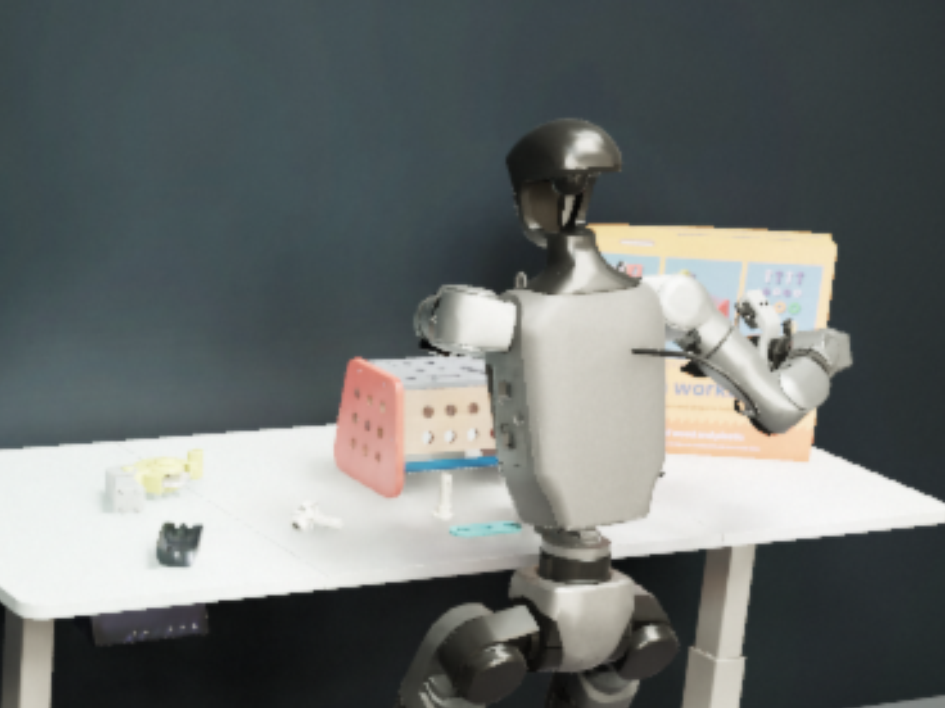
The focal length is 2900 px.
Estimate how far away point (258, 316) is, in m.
4.090
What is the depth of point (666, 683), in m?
4.685
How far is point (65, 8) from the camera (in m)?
3.796
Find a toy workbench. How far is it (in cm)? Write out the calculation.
Position in the image: (383, 401)
Endpoints: (412, 359), (416, 471)
Size in the image = √((416 - 412)² + (471 - 359)²) = 112 px
True size ≈ 15.2 cm
Distance = focal length · true size / size in the image = 2900 · 15.2 / 112 = 393.6 cm
